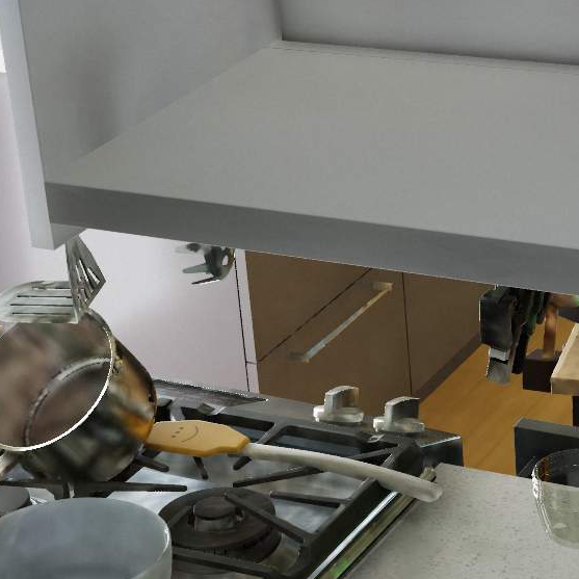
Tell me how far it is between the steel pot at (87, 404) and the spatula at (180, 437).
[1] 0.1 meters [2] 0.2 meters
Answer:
1
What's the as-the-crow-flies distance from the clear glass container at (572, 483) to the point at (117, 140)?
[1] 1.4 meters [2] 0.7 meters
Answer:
2
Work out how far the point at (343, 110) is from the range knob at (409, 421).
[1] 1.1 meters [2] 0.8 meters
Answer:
2
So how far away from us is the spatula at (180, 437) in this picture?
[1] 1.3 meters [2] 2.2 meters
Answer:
2
